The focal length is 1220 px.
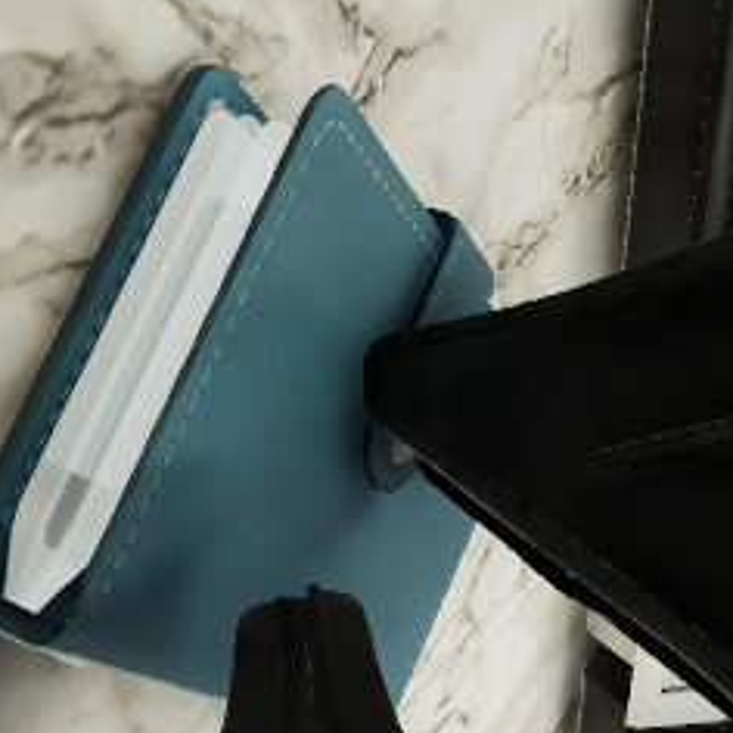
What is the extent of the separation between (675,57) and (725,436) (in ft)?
0.61

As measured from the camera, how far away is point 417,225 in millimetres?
183

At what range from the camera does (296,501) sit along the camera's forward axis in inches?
6.86

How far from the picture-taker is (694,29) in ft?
0.99

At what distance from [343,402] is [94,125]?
0.05 meters

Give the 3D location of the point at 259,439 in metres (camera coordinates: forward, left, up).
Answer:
(0.161, 0.014, -0.010)

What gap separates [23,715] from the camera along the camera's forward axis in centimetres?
16.9

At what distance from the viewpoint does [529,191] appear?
0.28 metres

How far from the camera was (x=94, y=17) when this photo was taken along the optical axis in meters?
0.15

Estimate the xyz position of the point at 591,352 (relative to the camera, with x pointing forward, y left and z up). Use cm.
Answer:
(16.4, -2.9, 0.2)

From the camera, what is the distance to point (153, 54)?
0.16m

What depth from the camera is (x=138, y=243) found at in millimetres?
159

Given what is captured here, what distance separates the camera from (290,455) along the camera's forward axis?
16.9 centimetres

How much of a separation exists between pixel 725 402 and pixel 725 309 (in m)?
0.01

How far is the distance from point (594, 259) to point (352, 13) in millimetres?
148

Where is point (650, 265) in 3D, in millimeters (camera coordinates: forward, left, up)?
(157, -35, 13)
